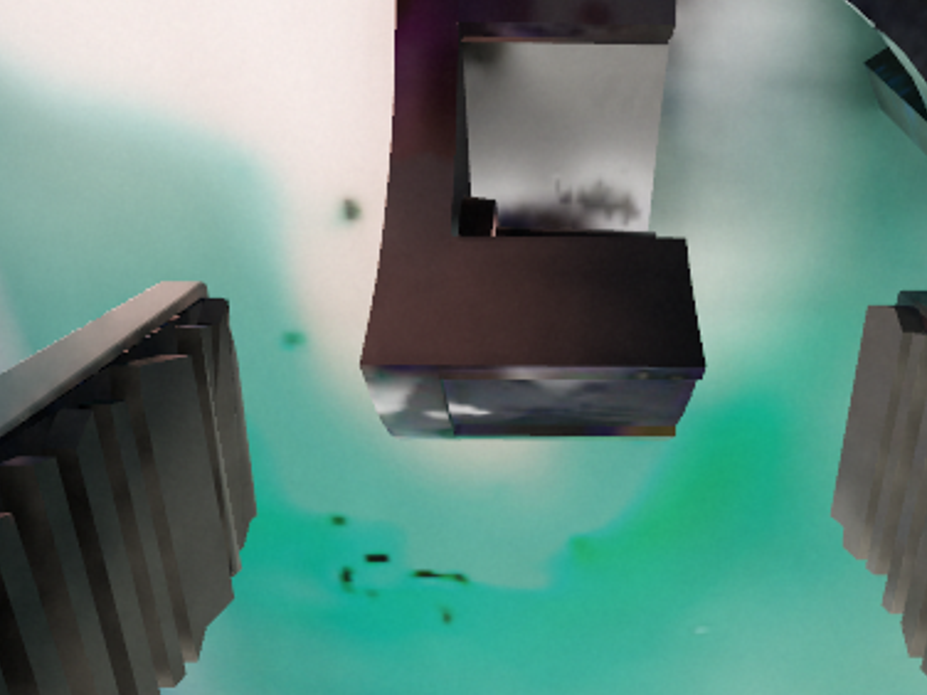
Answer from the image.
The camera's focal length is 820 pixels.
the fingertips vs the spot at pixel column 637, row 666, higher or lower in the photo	Higher
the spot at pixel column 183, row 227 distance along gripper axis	8 cm
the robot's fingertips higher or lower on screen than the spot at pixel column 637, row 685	Higher
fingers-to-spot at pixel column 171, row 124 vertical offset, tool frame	2 cm up
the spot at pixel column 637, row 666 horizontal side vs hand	Right
